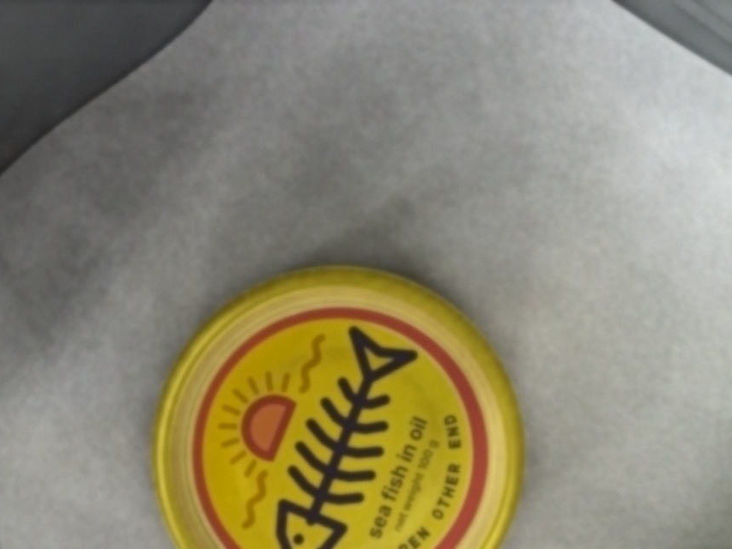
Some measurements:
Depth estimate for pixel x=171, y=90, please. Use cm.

22.3 centimeters.

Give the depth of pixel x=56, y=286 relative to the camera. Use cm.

Roughly 22.2 centimeters from the viewpoint.

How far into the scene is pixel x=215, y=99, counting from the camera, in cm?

22.3 centimeters.

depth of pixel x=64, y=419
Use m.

Pixel x=64, y=419 sits about 0.221 meters away.

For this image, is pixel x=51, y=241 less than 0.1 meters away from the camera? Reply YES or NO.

NO

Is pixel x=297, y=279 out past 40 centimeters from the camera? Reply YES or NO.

NO

